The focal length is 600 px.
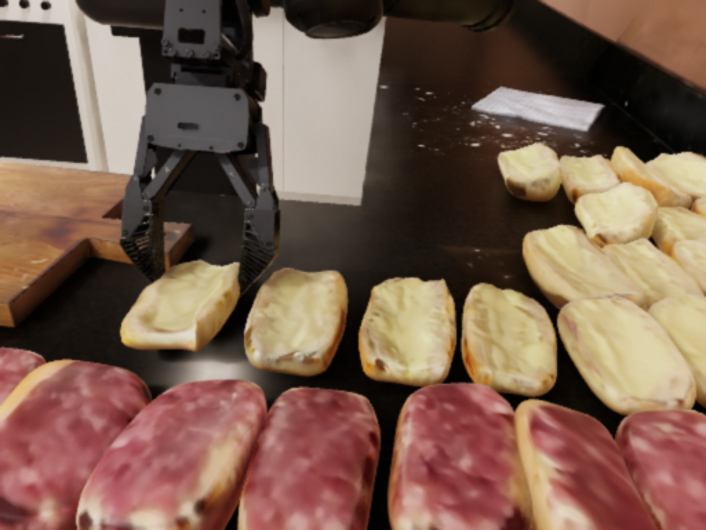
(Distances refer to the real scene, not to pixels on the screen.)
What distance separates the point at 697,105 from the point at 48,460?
95.1cm

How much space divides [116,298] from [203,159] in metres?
0.569

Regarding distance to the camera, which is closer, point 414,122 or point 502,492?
point 502,492

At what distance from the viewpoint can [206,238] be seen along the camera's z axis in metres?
0.613

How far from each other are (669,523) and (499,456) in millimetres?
92

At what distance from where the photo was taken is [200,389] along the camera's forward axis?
368 mm

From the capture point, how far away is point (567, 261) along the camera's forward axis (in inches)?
22.27

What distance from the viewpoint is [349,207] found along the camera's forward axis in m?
0.696

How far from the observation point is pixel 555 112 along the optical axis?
43.12 inches

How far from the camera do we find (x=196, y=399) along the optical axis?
35.7 cm

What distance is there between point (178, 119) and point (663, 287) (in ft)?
1.438

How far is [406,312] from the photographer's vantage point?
47.5 cm

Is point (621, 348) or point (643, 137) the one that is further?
point (643, 137)

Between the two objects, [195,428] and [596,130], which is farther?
[596,130]

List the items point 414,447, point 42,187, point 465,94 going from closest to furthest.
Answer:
point 414,447 < point 42,187 < point 465,94

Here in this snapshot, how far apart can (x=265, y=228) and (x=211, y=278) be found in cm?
6.9

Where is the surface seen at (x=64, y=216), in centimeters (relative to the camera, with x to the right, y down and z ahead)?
(-28.6, -4.8, 59.1)

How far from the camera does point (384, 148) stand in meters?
0.883

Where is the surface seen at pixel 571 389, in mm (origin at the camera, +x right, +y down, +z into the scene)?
(162, 92, 441)

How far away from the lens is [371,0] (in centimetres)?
43.6

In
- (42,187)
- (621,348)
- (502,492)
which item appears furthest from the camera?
(42,187)

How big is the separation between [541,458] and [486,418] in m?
0.045

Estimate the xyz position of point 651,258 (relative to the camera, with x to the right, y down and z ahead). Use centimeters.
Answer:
(29.1, -0.6, 58.1)
